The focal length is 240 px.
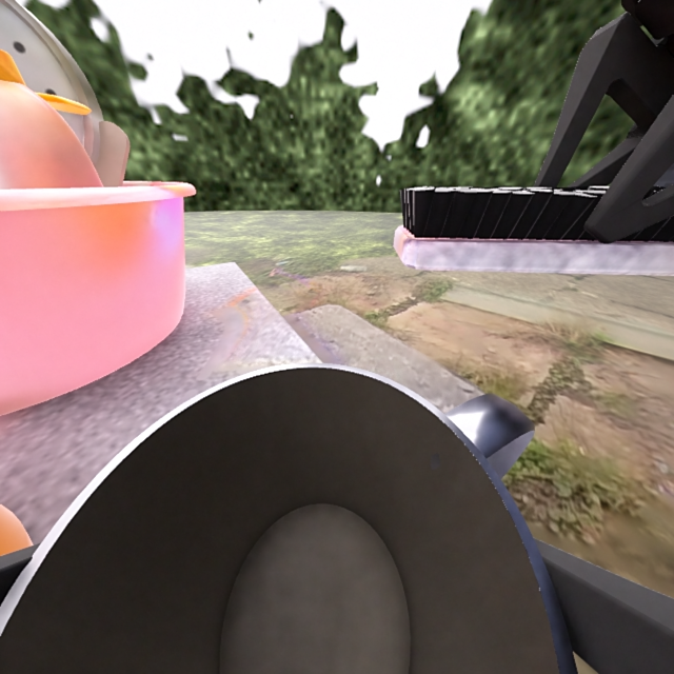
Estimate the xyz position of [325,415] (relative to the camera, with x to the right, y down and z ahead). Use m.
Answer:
(-0.004, 0.028, 0.086)

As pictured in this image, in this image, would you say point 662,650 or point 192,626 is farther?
point 192,626

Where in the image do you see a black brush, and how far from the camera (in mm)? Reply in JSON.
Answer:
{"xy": [475, 242], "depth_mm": 106}

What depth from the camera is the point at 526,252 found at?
0.344ft

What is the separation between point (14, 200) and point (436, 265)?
7.85 inches

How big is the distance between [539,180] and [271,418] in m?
0.184

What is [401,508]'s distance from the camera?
0.086 metres

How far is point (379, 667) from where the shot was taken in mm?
82

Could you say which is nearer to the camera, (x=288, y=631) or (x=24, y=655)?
(x=24, y=655)

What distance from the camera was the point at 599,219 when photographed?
0.097 m

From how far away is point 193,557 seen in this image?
0.240 feet

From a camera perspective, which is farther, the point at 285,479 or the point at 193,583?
the point at 285,479

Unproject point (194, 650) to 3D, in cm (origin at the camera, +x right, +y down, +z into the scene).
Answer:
(-4.2, 9.3, 7.0)

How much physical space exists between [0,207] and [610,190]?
262 millimetres

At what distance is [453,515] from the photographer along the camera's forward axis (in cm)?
6.0

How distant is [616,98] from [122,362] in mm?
371

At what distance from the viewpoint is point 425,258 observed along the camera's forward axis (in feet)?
0.360

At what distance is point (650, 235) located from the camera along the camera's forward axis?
0.107 meters
